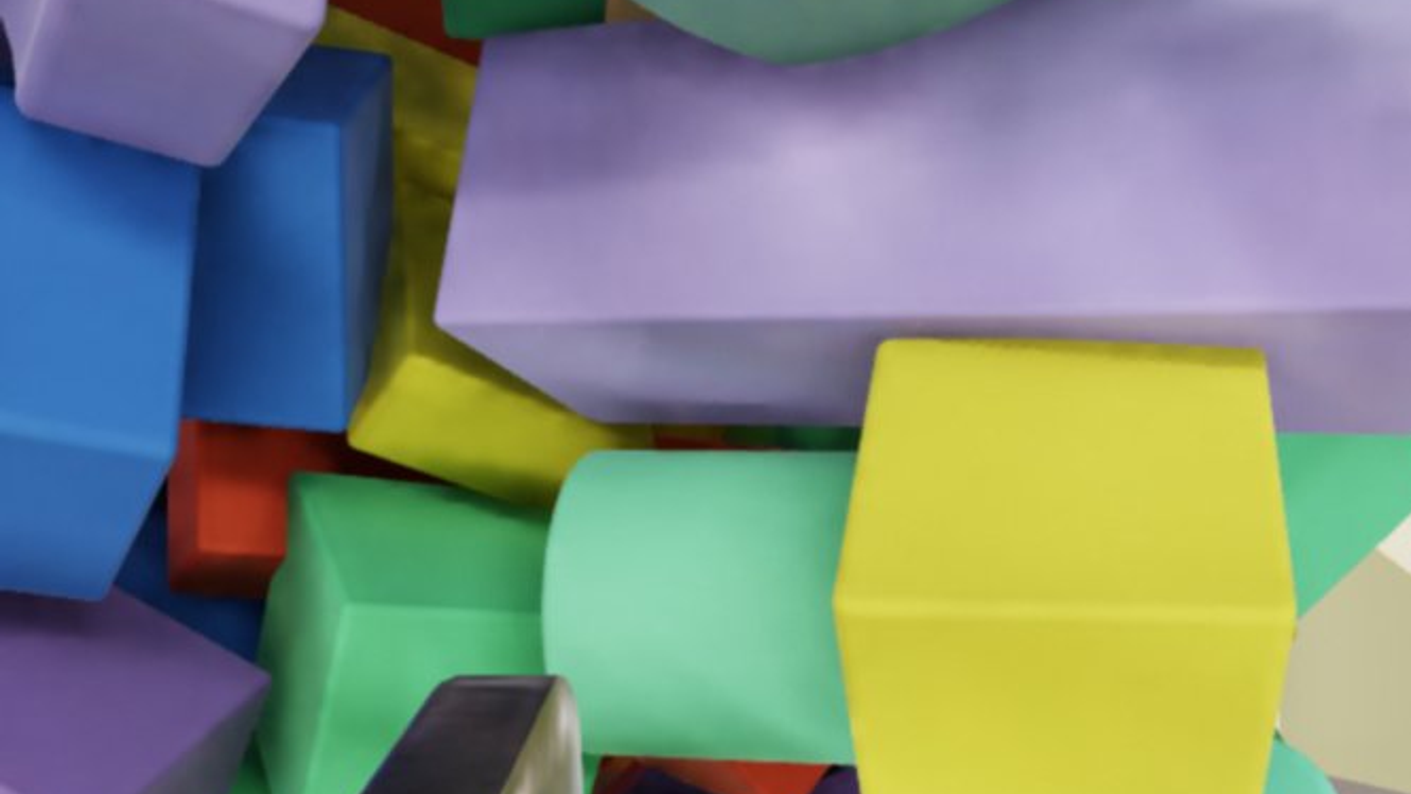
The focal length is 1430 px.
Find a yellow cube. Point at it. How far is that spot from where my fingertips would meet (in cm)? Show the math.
Where the fingertips would meet: at (1063, 793), depth ≈ 8.7 cm
Yellow cube: at (1044, 657), depth ≈ 11.5 cm
Forward = object depth − fingertip depth = 11.5 − 8.7 = 2.8 cm
Right of the fingertips ≈ 0.3 cm
Down from the fingertips ≈ -0.7 cm
Straight-line distance = √(forward² + right² + down²) = √(2.8² + 0.3² + (-0.7)²) = 2.9 cm
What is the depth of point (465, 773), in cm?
6.5
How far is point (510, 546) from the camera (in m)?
0.180
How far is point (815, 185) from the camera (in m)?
0.141
